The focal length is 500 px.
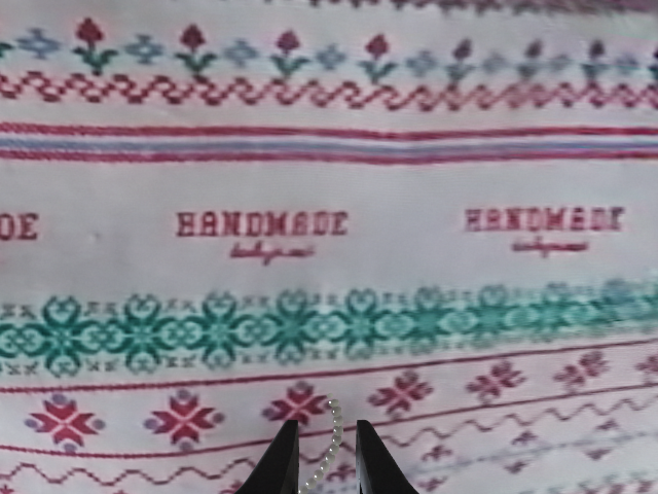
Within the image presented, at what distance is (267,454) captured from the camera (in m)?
0.108

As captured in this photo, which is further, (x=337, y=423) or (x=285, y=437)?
(x=337, y=423)

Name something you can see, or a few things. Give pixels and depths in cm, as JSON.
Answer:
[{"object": "white pearl bracelet", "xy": [328, 459], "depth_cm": 14.1}]

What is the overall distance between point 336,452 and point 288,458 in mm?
38

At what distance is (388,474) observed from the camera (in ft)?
0.325

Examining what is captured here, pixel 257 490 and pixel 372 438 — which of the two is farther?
pixel 372 438

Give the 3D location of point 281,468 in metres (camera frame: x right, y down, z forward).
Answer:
(-0.010, 0.045, 0.102)

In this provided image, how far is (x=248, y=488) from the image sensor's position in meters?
0.094

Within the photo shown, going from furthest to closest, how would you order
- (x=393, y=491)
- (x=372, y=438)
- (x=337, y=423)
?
(x=337, y=423), (x=372, y=438), (x=393, y=491)

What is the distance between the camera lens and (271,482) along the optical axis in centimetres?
9.6

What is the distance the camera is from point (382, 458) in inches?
4.18

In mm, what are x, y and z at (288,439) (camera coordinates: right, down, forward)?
(-9, 45, 116)

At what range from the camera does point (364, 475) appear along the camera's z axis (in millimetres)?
106

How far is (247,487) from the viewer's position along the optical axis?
0.094 metres

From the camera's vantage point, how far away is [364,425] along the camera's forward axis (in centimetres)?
12.4
